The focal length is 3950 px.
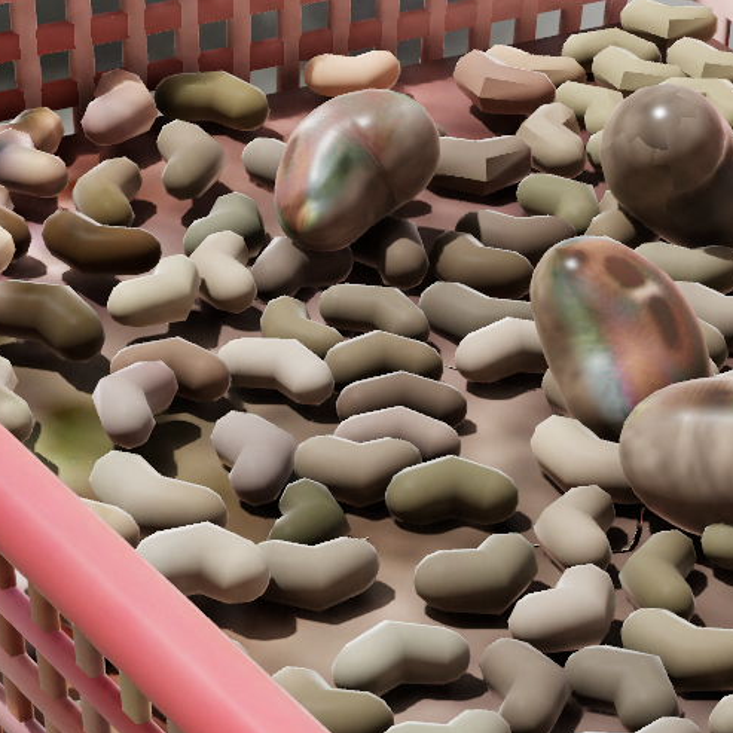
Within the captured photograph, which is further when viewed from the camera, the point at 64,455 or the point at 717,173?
the point at 717,173

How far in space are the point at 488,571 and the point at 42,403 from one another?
8.1 cm

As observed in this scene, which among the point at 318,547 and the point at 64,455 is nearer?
the point at 318,547

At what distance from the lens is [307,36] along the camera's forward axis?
0.662 m

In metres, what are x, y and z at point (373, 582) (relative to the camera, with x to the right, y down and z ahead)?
(0.001, 0.029, 0.524)

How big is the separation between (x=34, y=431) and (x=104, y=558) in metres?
0.149

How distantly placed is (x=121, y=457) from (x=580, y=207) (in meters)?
0.114

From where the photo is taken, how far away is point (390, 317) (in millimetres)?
579

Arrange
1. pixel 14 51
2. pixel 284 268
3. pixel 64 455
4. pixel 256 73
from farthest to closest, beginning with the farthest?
pixel 256 73
pixel 14 51
pixel 284 268
pixel 64 455

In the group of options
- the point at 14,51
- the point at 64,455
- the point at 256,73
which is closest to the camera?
the point at 64,455

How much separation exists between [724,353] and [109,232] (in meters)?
0.093

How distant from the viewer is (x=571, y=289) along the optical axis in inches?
21.44

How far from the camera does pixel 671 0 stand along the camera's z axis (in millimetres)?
748

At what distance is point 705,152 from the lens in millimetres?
593

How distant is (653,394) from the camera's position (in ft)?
1.752

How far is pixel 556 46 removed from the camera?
0.684 meters

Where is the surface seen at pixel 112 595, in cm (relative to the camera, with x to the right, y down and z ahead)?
(-2.6, 2.3, 40.2)

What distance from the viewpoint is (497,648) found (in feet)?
1.639

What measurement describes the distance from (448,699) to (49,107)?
0.569ft

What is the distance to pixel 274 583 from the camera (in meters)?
0.513

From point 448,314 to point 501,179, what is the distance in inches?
1.97

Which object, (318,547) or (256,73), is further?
(256,73)

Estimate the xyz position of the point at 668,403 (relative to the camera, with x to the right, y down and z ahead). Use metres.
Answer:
(0.040, 0.005, 0.530)
